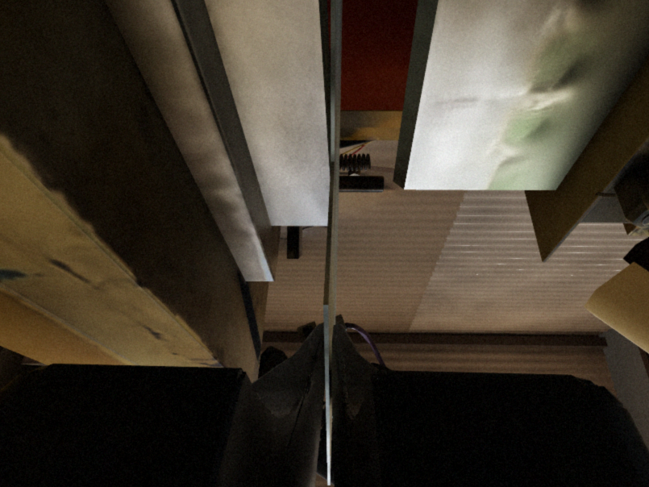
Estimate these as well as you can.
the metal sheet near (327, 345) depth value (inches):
3.3
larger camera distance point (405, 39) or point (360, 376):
point (405, 39)
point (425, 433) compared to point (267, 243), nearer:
point (425, 433)
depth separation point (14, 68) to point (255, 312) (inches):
10.1
